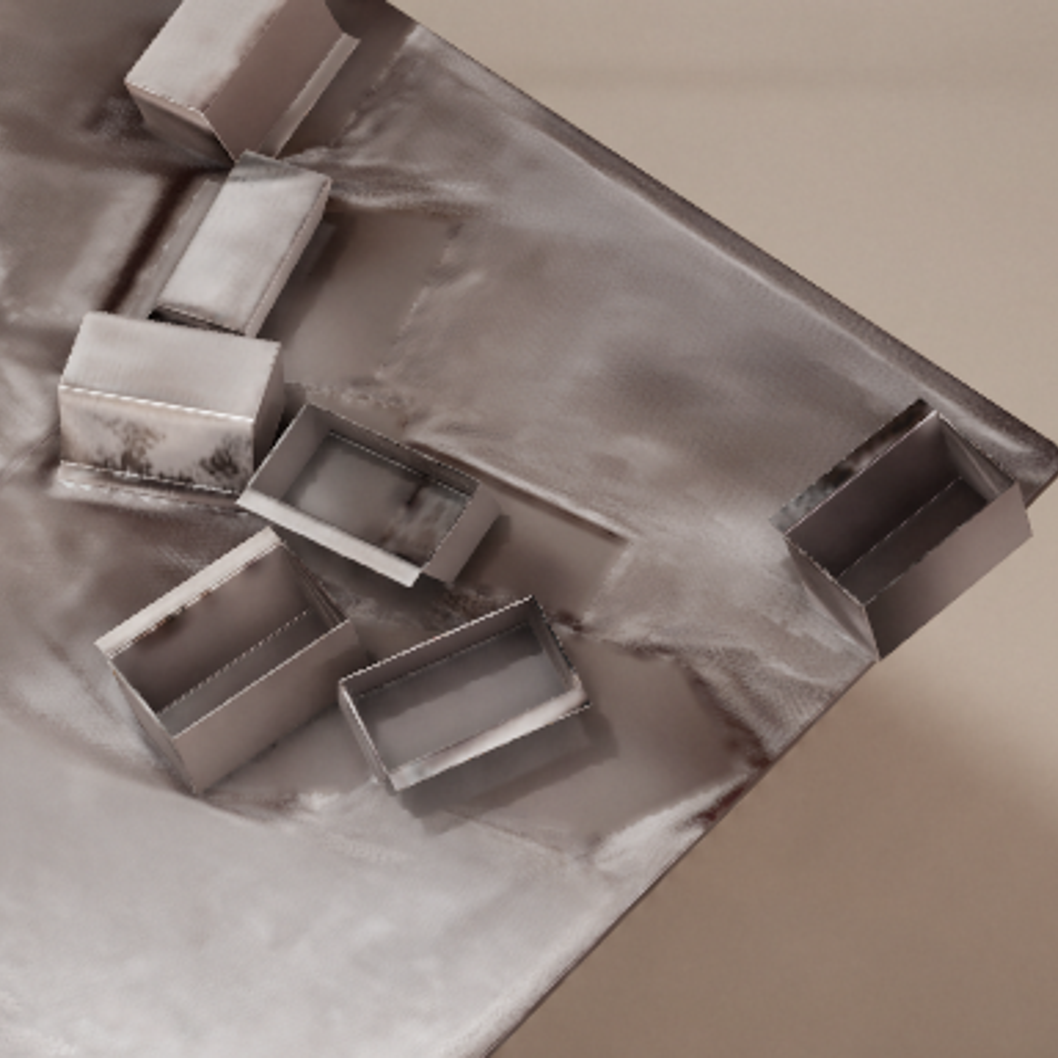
depth of the small metal box at (202, 681) About 6.9 feet.
Is the small metal box at (202, 681)'s width under 0.2 feet? Return a boolean. False
